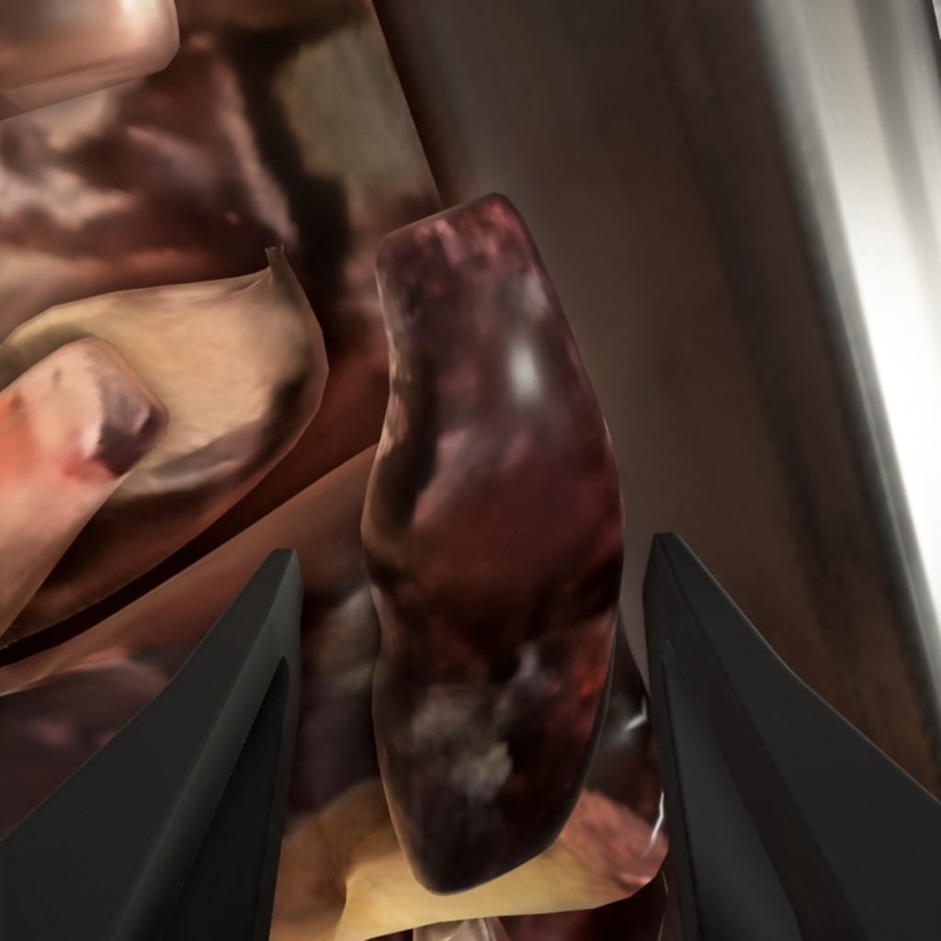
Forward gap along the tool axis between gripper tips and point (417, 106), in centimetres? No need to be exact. 13 centimetres.
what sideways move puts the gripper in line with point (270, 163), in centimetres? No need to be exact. 4 centimetres to the left.
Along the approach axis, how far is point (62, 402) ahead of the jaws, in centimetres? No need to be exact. 2 centimetres.
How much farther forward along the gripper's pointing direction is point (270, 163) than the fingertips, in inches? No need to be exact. 3 inches.
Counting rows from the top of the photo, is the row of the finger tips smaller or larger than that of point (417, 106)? Larger.
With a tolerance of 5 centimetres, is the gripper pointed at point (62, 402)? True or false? False.
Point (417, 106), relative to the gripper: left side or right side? Left.
